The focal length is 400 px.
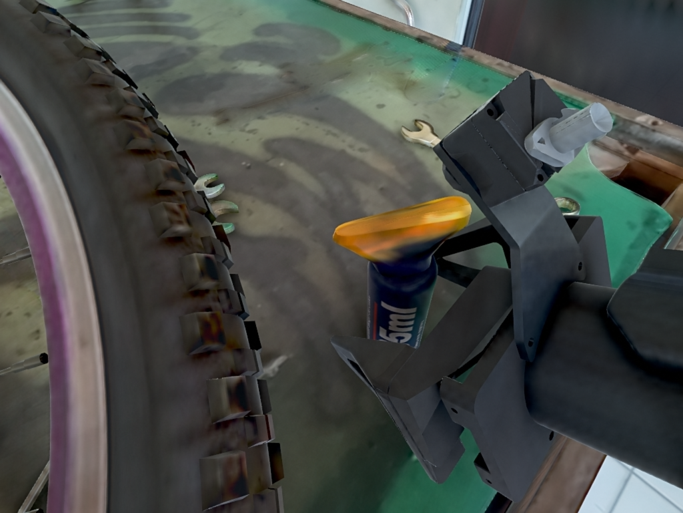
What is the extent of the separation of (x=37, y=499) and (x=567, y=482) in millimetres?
295

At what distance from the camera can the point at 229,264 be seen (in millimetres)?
139

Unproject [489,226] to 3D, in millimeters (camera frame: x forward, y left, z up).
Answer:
(194, -73, 15)

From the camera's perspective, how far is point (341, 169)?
0.379 metres

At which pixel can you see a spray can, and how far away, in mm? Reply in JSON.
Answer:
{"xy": [414, 271], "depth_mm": 187}

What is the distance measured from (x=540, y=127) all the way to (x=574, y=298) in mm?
69

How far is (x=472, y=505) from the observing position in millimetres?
214

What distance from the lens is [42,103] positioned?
0.499 feet

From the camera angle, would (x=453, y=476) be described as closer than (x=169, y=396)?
No

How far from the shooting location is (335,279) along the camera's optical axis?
0.304 m

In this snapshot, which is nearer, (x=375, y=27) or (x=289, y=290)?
(x=289, y=290)

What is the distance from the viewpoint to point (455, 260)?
0.311 meters

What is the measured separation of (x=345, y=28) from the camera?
554 millimetres

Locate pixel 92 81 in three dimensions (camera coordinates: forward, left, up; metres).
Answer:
(0.149, 0.094, 0.066)

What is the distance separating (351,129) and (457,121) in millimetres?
112

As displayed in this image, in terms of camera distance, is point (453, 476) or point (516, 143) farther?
point (453, 476)

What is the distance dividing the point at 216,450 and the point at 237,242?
241mm

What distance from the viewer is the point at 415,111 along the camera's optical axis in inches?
16.99
